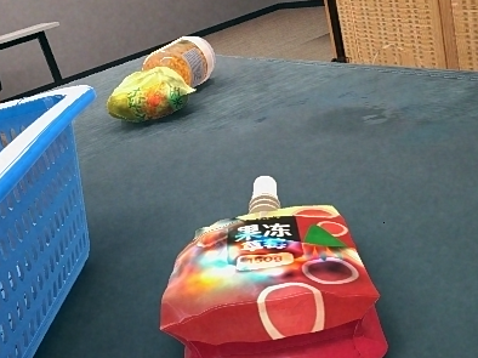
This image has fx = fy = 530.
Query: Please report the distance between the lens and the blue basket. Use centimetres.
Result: 28.0 centimetres
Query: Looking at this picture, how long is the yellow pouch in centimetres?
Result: 9.7 centimetres
